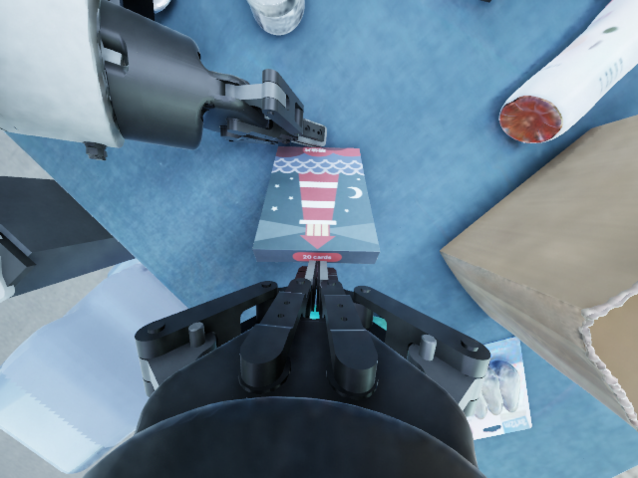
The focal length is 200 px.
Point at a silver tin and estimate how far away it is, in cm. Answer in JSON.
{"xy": [284, 23], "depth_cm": 20.9}
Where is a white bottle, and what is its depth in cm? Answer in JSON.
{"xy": [536, 108], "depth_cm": 19.0}
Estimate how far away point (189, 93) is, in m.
0.13
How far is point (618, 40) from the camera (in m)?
0.17
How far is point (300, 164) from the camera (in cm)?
21.3
